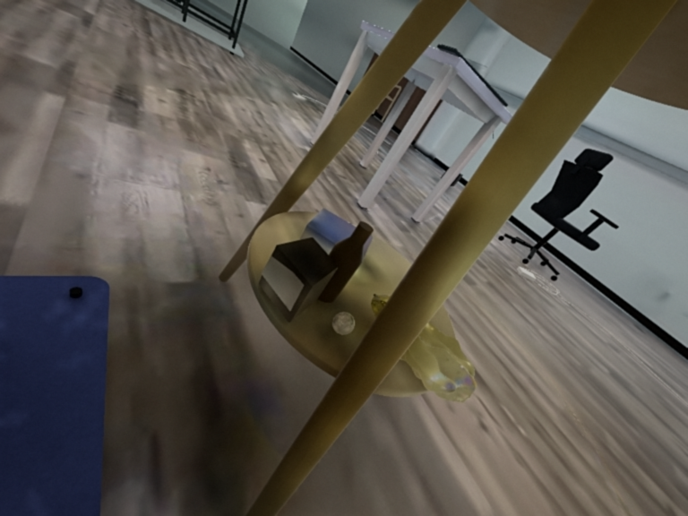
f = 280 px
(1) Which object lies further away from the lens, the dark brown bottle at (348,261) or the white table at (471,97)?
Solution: The white table.
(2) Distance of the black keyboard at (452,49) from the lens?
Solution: 1111 mm.
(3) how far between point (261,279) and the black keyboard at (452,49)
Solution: 1278 mm.
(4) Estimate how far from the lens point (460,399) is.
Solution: 322 mm.
